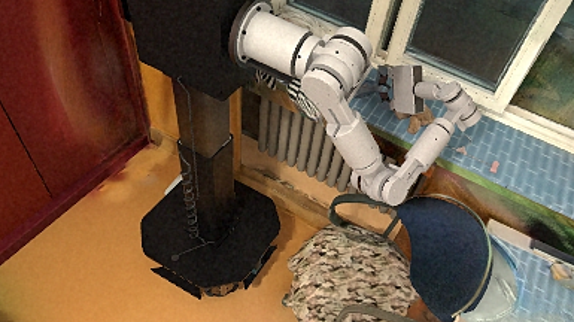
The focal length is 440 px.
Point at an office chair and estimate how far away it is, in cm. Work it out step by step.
Pixel: (354, 267)
Opposite edges: (291, 285), (491, 258)
Size in pixels = sqrt((491 - 291)**2 + (285 - 258)**2) = 202 px
Physical size ~ 73.9 cm
Distance = focal length * physical size / size in pixels = 440 * 73.9 / 202 = 161.0 cm
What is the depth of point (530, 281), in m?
1.498
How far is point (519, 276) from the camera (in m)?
1.503
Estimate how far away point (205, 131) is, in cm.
134.0
